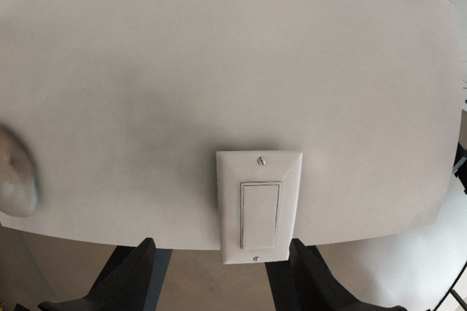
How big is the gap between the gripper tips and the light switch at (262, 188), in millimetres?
63 millimetres
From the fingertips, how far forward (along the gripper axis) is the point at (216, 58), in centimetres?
11.0 centimetres
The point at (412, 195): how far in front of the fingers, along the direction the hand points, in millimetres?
88 millimetres
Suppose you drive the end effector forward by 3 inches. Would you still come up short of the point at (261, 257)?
No
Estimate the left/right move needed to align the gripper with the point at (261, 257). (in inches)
Right 1.4 inches
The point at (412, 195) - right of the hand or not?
Yes
